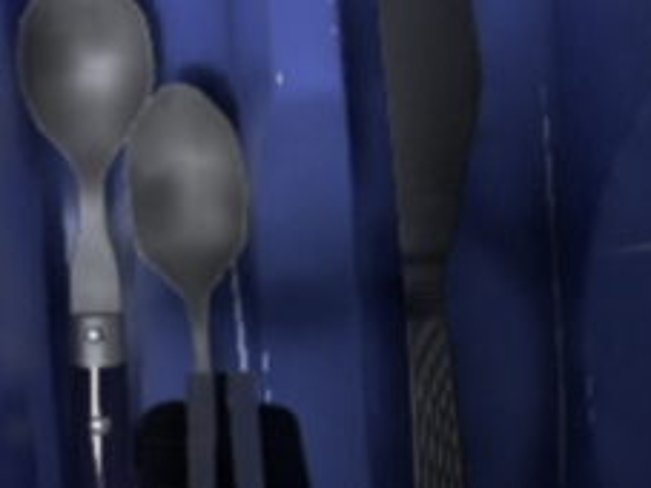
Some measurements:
Distance, the knife at pixel column 448, row 76 to the teaspoon at pixel column 61, row 35?
Answer:
8.1 cm
Say whether the spot at column 334, row 299 sits closer to the lens than the spot at column 12, row 411 does. Yes or no?
Answer:
no
How far into the scene is the silver spoon at pixel column 164, row 199, counting from the camera?
Answer:
21.6 cm
Find the real distance, not the image one, between the spot at column 127, row 99 and the silver spoon at pixel column 164, row 199.
Answer:
2.3 cm
distance from the spot at column 334, row 299 to the spot at column 12, row 411?
Answer:
7.0 cm
Say the depth of the spot at column 213, row 414.
Answer:
16.0 cm
